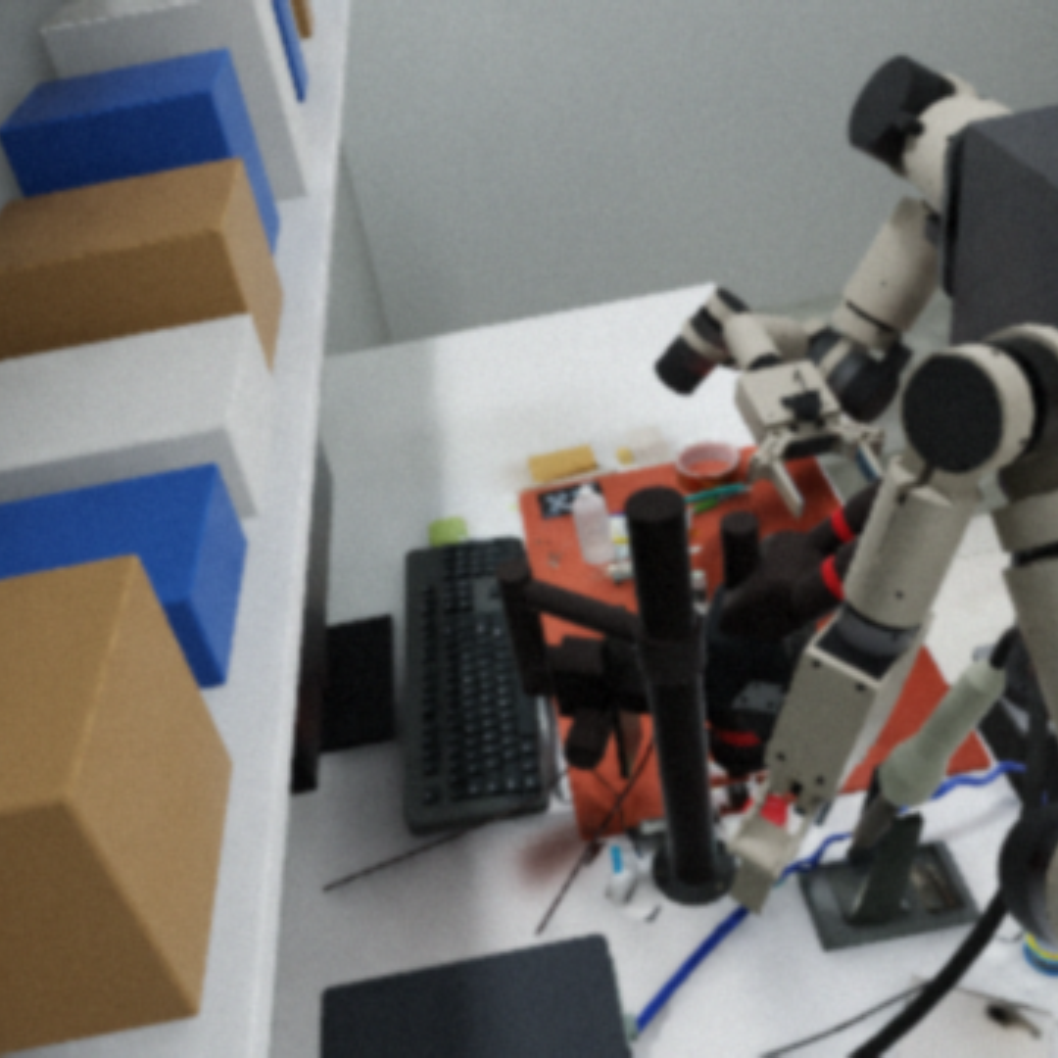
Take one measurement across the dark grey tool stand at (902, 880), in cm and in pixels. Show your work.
Real size ≈ 14.0 cm
Edges: (811, 914), (957, 861)
Size in pixels = √((957 − 811)² + (914 − 861)²) = 155 px
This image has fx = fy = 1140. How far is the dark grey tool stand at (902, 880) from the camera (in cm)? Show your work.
Distance from the camera = focal length × real size ÷ size in pixels = 1140 × 14.0 ÷ 155 = 103.0 cm
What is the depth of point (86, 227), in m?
0.685
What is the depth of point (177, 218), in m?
0.672
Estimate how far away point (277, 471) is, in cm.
62.3
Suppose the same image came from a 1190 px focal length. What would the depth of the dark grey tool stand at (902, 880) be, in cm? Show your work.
Distance from the camera = focal length × real size ÷ size in pixels = 1190 × 14.0 ÷ 155 = 107.5 cm
